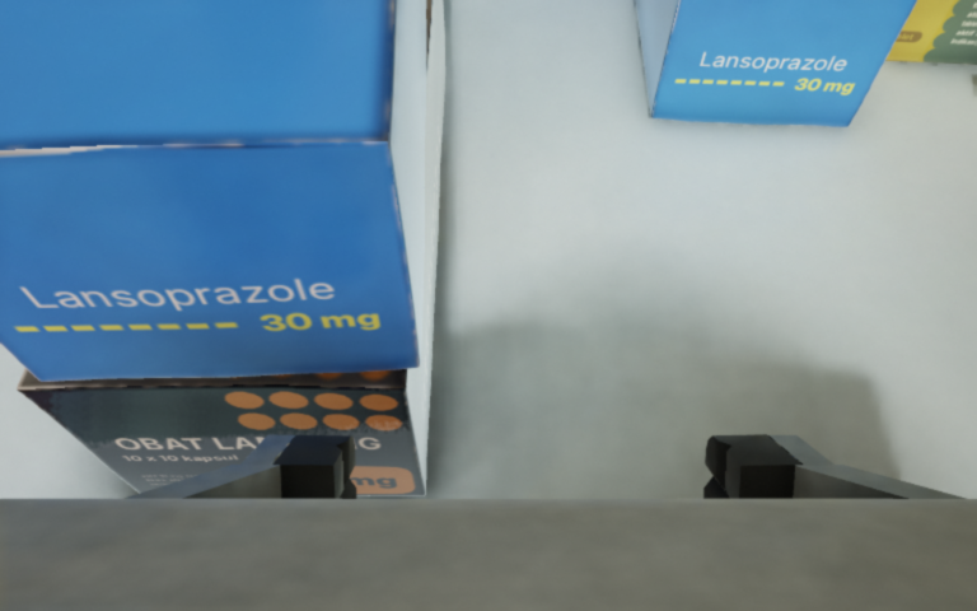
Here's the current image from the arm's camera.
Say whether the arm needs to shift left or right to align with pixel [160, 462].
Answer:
Left
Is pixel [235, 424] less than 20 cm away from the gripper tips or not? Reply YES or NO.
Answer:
YES
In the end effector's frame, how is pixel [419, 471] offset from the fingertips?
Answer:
Left 2.5 cm, then down 1.8 cm, then forward 4.6 cm
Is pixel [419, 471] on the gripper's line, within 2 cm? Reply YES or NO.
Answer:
NO
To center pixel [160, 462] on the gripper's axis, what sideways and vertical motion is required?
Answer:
Left 8.6 cm, then down 1.4 cm
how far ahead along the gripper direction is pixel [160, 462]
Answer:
4.1 cm
